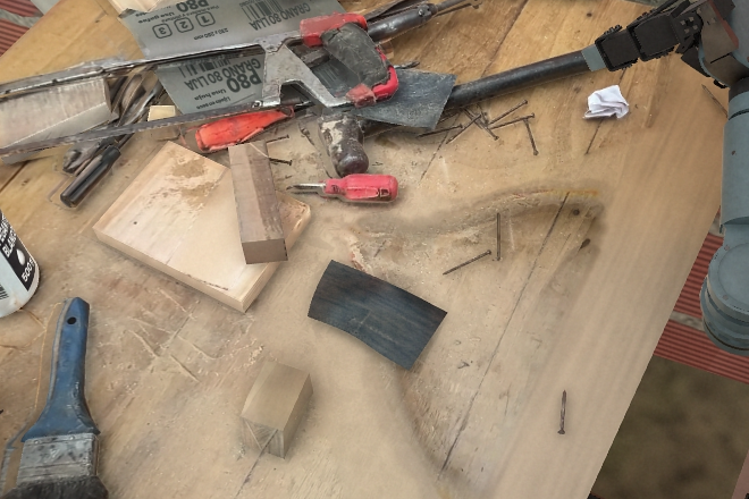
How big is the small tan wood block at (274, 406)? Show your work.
Real size ≈ 6.9 cm
Edges: (257, 448), (292, 367)
Size in pixels = √((292 - 257)² + (448 - 367)²) = 88 px
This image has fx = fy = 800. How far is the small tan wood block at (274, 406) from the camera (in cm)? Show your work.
Depth = focal length · real size / size in pixels = 800 · 6.9 / 88 = 62.7 cm
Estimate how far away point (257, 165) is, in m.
0.73
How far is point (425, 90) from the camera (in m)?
0.81
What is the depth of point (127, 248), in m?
0.74
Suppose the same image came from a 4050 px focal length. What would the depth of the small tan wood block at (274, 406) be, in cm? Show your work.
Depth = focal length · real size / size in pixels = 4050 · 6.9 / 88 = 317.6 cm
